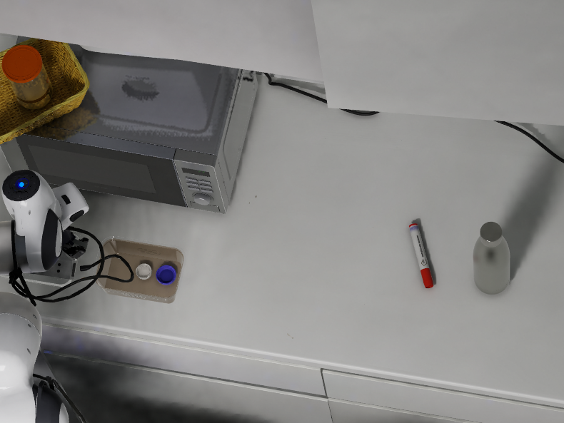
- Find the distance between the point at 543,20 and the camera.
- 3.66 m
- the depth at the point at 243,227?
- 4.68 m
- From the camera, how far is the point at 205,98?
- 4.51 m
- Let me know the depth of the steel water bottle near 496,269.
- 4.46 m
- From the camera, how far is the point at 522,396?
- 4.51 m
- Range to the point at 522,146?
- 4.70 m
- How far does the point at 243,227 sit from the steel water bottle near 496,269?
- 0.53 m
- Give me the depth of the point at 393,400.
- 4.71 m
